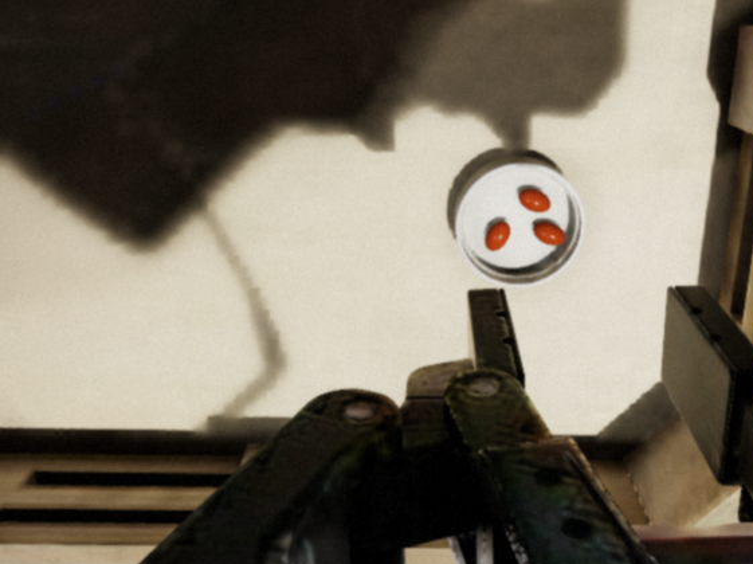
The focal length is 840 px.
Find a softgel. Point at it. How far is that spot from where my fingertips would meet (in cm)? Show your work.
Where the fingertips would meet: at (582, 331), depth ≈ 17.1 cm
Softgel: at (498, 228), depth ≈ 26.1 cm
Forward = object depth − fingertip depth = 26.1 − 17.1 = 9.0 cm
Right of the fingertips ≈ -0.9 cm
Down from the fingertips ≈ -2.3 cm
Straight-line distance = √(forward² + right² + down²) = √(9.0² + (-0.9)² + (-2.3)²) = 9.3 cm
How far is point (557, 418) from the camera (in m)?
0.290
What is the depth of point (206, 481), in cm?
28.2
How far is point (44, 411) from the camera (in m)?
0.285
